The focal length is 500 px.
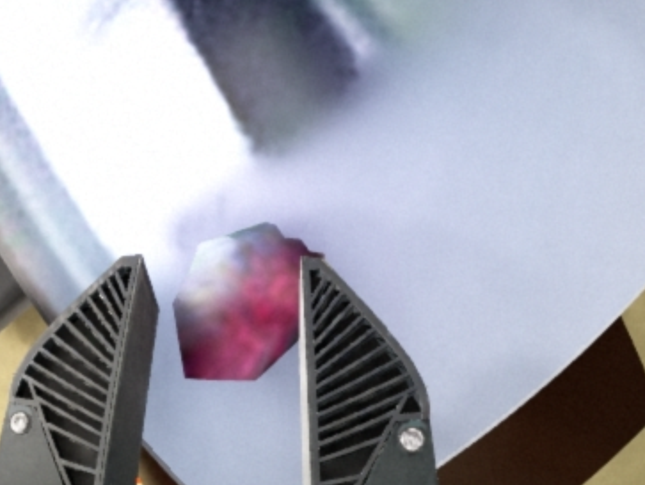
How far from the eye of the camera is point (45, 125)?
14.5 centimetres

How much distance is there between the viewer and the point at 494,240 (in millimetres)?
164

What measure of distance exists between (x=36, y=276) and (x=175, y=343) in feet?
0.175

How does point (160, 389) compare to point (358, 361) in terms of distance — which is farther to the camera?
point (160, 389)

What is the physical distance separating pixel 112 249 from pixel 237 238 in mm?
51

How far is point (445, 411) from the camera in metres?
0.169

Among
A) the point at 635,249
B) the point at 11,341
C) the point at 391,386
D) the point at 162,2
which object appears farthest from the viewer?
the point at 11,341

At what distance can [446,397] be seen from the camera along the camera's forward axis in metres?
0.168

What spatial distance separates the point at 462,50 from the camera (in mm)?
155

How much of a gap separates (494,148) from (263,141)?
7.7 centimetres

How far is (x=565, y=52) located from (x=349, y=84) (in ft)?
0.276

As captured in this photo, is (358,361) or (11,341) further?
(11,341)

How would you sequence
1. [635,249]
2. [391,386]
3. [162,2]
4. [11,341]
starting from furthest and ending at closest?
1. [11,341]
2. [635,249]
3. [162,2]
4. [391,386]

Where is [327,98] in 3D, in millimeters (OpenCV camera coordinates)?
(2, -45, 153)

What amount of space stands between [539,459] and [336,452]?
0.347 metres

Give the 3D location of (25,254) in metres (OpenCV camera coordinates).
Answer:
(-0.100, 0.007, 0.149)

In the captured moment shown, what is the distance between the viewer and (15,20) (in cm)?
13.9

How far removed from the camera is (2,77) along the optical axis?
0.463ft

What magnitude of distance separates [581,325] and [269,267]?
12.3cm

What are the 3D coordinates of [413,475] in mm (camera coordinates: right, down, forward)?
(18, 45, 88)

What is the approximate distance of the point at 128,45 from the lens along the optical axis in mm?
145

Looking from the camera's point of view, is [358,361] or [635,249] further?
[635,249]

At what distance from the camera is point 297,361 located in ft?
0.530
